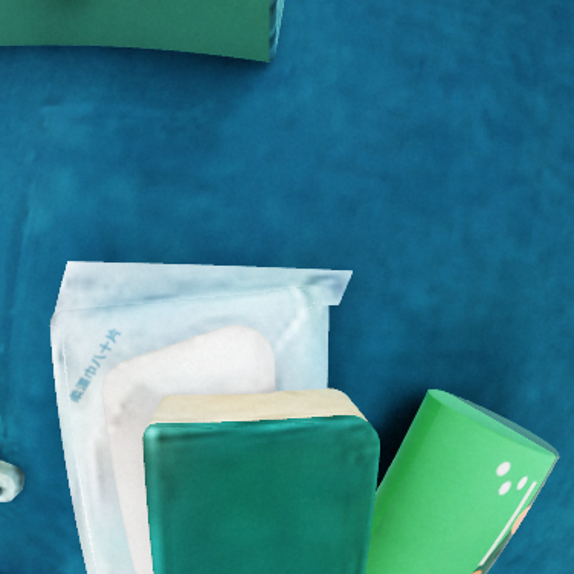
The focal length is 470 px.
<question>How far from the camera would you say the light blue wipes pack @ <235, 330> is? Give it in centimetres. Leave out the unit.</question>
<answer>17</answer>
<question>How far from the camera would you say the surface at <199, 19> is? Give it in centimetres. Leave out the unit.</question>
<answer>17</answer>
<question>How far from the camera would you say the surface at <151, 246> is? Give it in centimetres. Leave out the unit.</question>
<answer>22</answer>
<question>How far from the camera would you say the surface at <490, 428> is? Give it in centimetres. Leave out the unit.</question>
<answer>16</answer>
